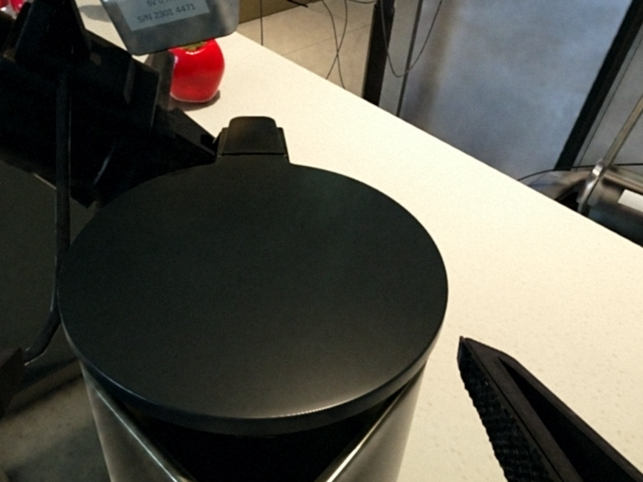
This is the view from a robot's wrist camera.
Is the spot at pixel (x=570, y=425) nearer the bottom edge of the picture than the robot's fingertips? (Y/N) Y.
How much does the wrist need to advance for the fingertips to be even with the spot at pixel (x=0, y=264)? Roughly 27.2 cm.
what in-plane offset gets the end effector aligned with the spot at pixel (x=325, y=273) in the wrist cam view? 2.5 cm to the right; 0.4 cm up.
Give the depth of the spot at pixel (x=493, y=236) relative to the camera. Roughly 45.2 cm.
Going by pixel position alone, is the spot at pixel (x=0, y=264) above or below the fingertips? Above.
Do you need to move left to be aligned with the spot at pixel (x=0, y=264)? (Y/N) Y.
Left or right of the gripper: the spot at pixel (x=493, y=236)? Right.
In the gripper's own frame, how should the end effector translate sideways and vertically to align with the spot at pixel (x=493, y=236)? 19.9 cm to the right; 10.3 cm down.
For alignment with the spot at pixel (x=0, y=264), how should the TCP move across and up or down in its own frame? 19.9 cm to the left; 10.9 cm down.
